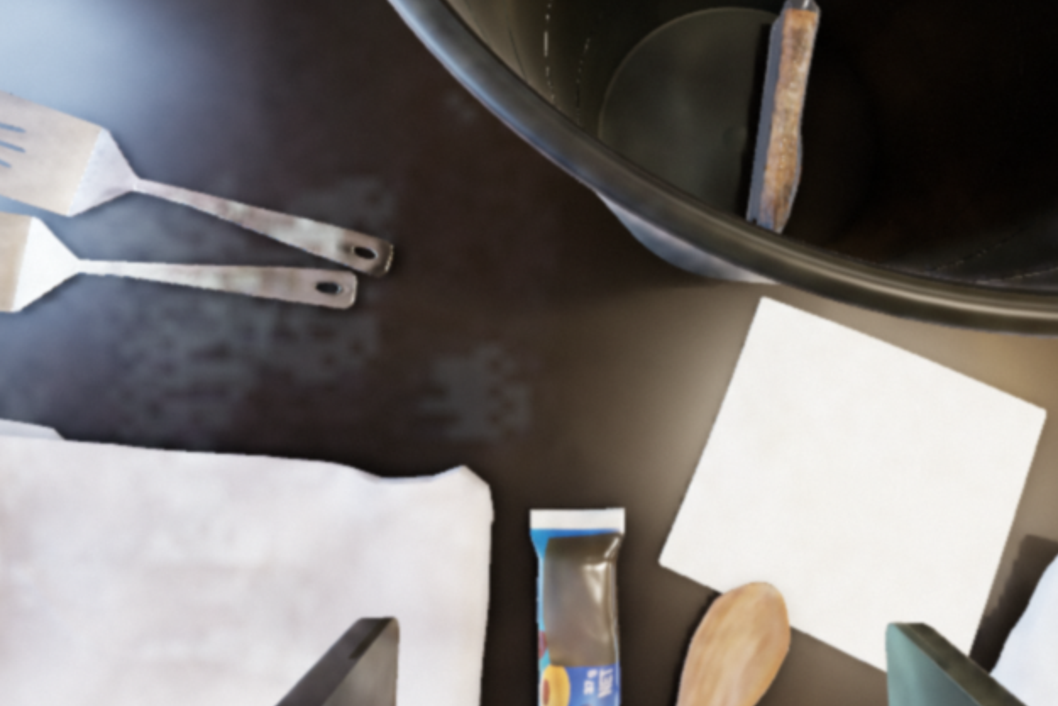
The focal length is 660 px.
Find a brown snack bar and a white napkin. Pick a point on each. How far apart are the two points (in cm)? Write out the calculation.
Brown snack bar: pixel (781, 105), depth ≈ 34.8 cm
White napkin: pixel (891, 520), depth ≈ 35.7 cm
Difference in the image plane ≈ 22.9 cm
Depth difference = 35.7 − 34.8 = 0.9 cm
Straight-line distance = √(difference in the image plane² + depth difference²) = √(22.9² + 0.9²) = 22.9 cm
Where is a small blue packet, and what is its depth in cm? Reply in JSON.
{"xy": [583, 696], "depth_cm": 32.9}
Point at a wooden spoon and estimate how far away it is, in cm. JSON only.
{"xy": [720, 678], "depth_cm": 34.3}
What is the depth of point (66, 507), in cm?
34.3
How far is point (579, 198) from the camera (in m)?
0.383
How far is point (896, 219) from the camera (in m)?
0.324
